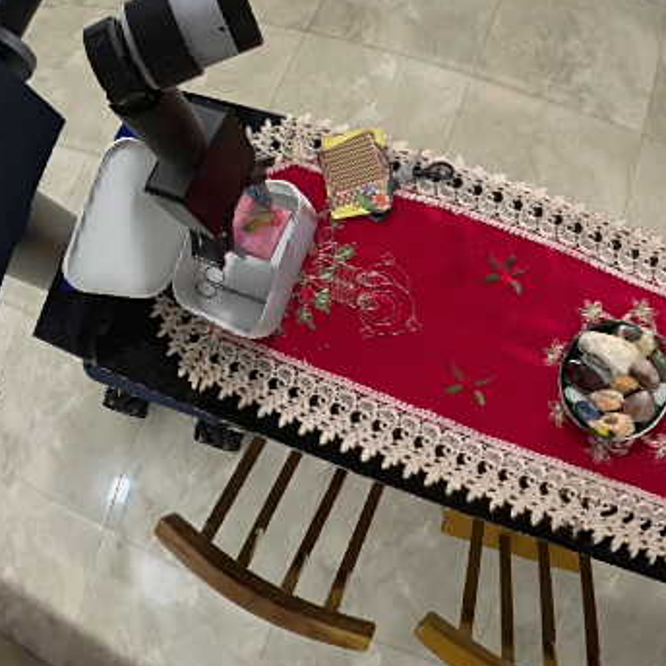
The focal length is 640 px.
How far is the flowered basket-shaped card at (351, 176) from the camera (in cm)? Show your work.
True span ≈ 8.3 cm
Endpoints: (327, 184), (390, 166)
Apparent span = sqrt((390 - 327)^2 + (184 - 166)^2) = 66 px
Distance from the camera = focal length * true span / apparent span = 640 * 8.3 / 66 = 80.5 cm
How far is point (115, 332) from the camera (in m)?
0.799
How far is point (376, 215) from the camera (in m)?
0.785
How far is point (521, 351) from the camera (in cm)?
74.7
